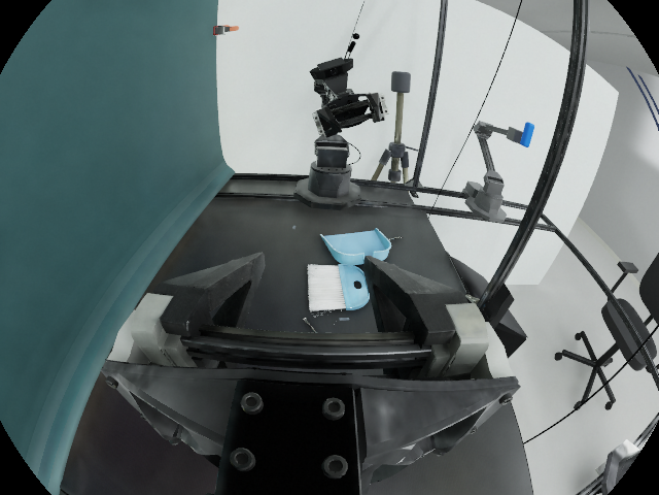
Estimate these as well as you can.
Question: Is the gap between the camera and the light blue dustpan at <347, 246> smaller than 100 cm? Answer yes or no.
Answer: yes

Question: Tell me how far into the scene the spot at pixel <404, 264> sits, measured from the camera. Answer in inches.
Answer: Estimated at 22.8 in.

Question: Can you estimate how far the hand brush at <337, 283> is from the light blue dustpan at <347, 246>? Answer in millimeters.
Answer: The distance is about 131 mm.

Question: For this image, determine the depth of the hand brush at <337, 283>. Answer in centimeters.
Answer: Its depth is about 51.0 cm.

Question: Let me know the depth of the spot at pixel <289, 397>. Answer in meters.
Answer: Depth: 0.050 m.

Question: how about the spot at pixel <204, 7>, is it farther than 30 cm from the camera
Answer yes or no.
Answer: yes

